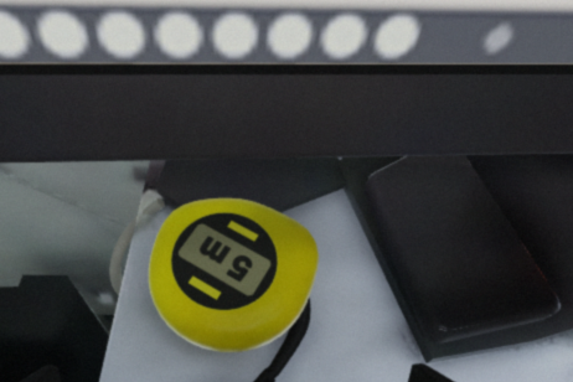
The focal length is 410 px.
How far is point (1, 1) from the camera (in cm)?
6.2
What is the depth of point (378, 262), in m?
0.196
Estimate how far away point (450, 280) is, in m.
0.172
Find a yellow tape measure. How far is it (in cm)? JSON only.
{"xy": [200, 294], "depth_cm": 14.8}
